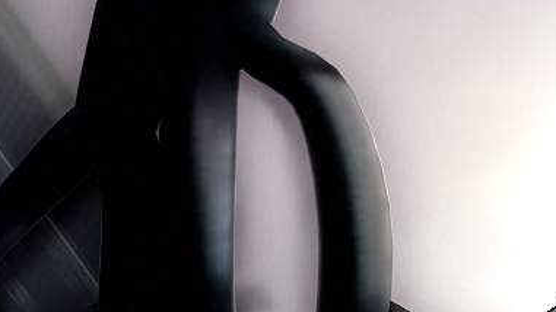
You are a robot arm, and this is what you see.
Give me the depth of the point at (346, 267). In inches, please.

~3.9in

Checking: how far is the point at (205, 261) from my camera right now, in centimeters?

~9.6cm

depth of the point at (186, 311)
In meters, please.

~0.096m

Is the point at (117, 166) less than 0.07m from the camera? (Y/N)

N

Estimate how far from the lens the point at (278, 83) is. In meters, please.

~0.098m

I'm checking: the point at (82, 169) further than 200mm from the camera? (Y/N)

N

